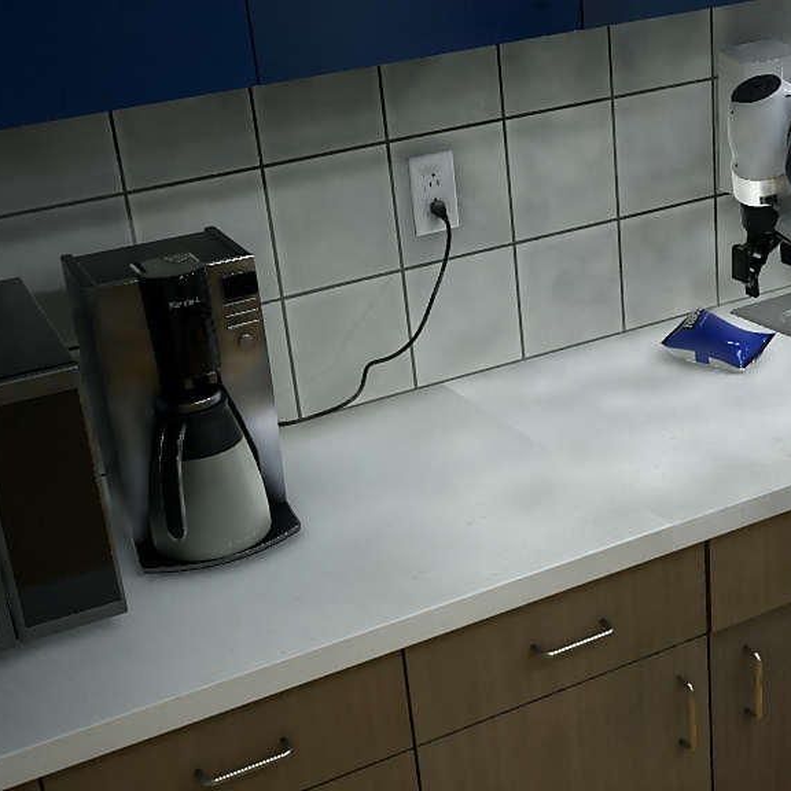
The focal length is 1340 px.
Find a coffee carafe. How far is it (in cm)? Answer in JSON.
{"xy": [197, 433], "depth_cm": 162.4}
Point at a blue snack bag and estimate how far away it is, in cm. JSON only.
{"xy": [732, 345], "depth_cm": 209.0}
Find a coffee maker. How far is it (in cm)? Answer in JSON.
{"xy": [155, 346], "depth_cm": 162.4}
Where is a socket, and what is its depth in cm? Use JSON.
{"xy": [425, 177], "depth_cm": 205.1}
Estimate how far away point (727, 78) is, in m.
2.23
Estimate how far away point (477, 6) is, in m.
1.61
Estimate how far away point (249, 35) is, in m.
1.50
